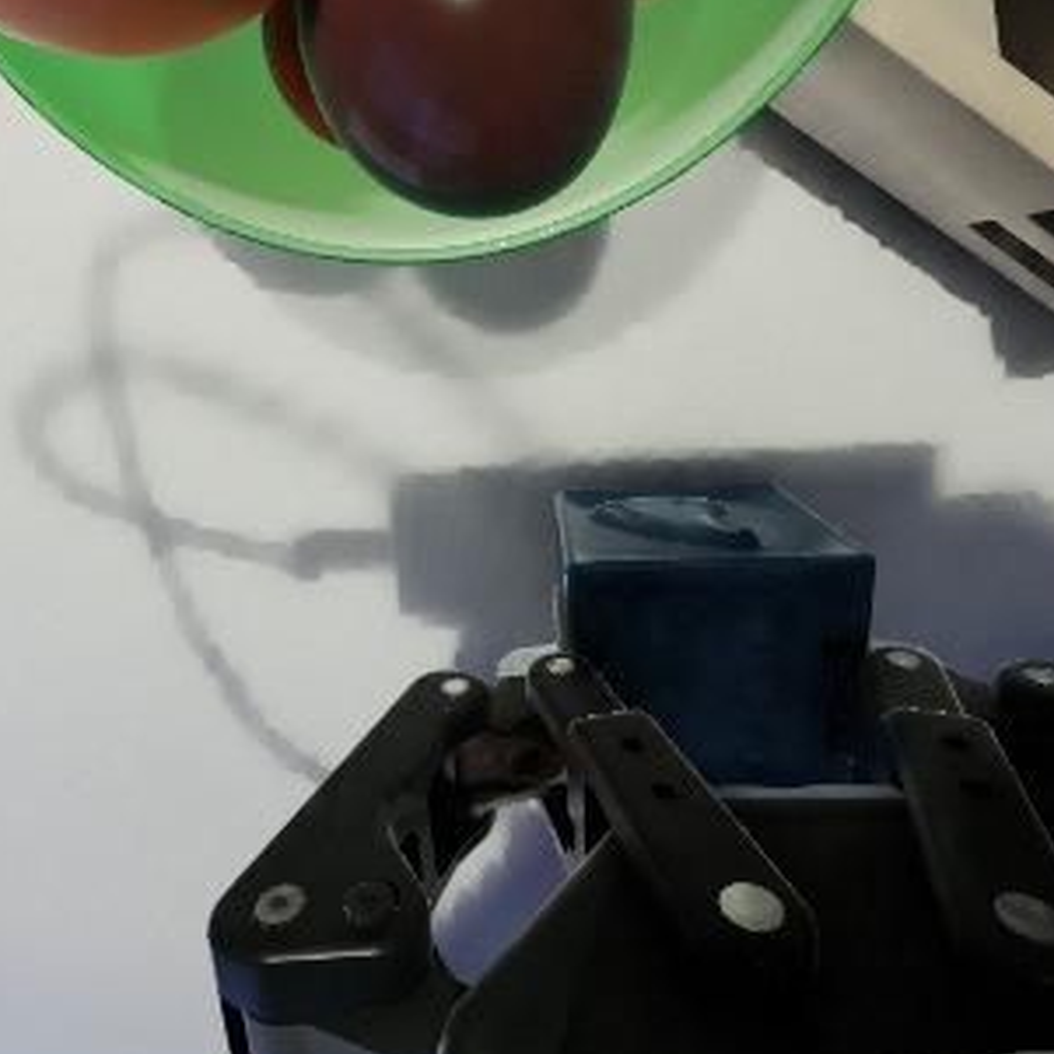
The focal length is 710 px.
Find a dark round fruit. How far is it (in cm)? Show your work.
Position in the image: (474, 40)
Edge pixels: (298, 12), (633, 12)
Size in pixels = 633 - 298 = 335 px
True size ~ 4.7 cm
Distance = focal length * true size / size in pixels = 710 * 4.7 / 335 = 10.0 cm
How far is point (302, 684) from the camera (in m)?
0.222
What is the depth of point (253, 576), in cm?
21.4
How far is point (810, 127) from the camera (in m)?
0.168
